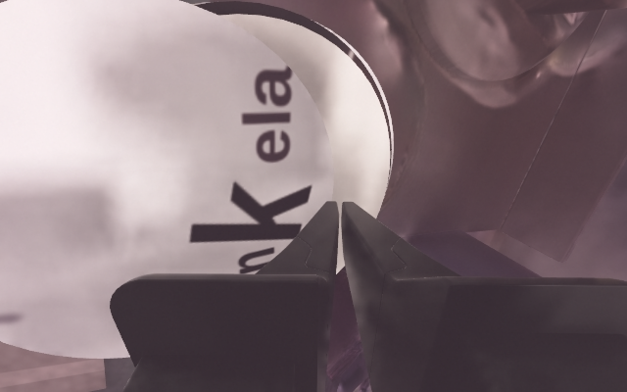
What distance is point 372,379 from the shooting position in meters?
0.075

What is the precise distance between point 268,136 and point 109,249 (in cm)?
6.9

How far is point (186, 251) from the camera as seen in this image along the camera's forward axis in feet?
0.377

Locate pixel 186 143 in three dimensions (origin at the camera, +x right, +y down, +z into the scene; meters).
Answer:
(-0.043, -0.018, 0.099)

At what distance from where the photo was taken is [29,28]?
0.234 ft

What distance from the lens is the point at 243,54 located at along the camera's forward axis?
0.313 feet

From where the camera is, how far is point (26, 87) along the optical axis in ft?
0.248

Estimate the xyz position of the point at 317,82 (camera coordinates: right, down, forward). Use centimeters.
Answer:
(0.2, -4.4, 11.4)

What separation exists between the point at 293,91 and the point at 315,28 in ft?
0.081

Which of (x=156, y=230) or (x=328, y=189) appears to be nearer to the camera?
(x=156, y=230)

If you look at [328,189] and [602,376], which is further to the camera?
[328,189]

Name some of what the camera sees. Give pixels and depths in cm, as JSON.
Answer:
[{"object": "dark-rimmed lid", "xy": [232, 5], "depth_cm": 9.3}]

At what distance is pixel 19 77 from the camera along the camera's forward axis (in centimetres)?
7.4

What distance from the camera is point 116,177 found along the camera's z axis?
9.3cm

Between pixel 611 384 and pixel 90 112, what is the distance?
120 millimetres

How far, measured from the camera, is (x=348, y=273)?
0.097m

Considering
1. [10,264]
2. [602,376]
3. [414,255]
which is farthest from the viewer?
[10,264]

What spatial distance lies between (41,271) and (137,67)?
73 millimetres
